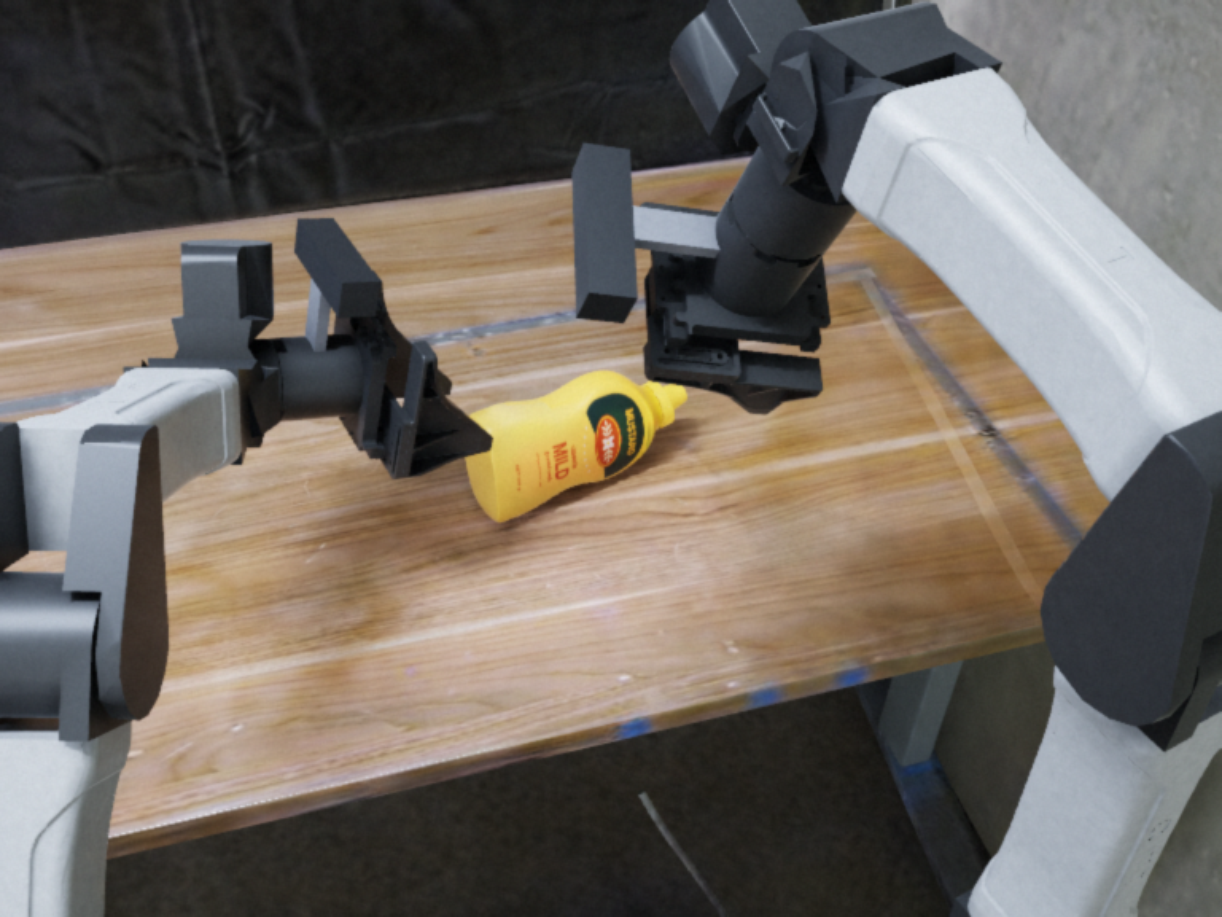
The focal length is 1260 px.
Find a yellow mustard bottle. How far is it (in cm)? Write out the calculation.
Position in the image: (562, 435)
Endpoints: (467, 475), (657, 399)
Size in the image = √((657 - 467)² + (475 - 399)²) = 205 px
Real size ≈ 17.0 cm
Distance = focal length · real size / size in the image = 1260 · 17.0 / 205 = 104.5 cm
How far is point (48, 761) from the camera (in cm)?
51.5
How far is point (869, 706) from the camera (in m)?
1.95
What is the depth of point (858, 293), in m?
1.30
